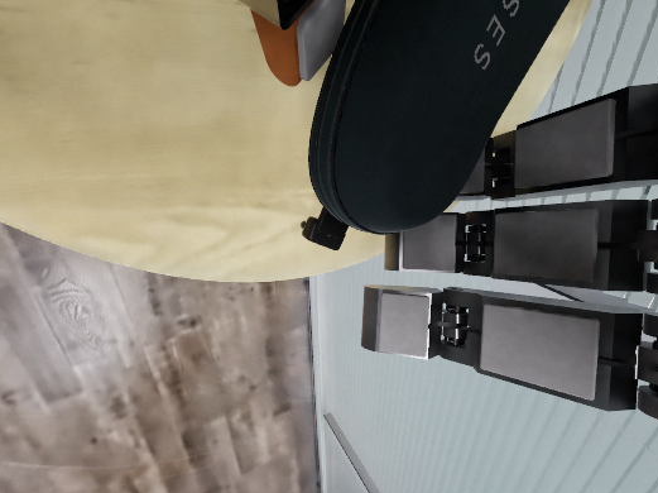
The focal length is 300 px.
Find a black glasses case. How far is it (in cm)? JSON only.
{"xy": [457, 65], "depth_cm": 9.3}
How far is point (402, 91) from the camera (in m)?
0.09
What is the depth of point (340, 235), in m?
0.14
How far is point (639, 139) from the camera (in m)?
0.10
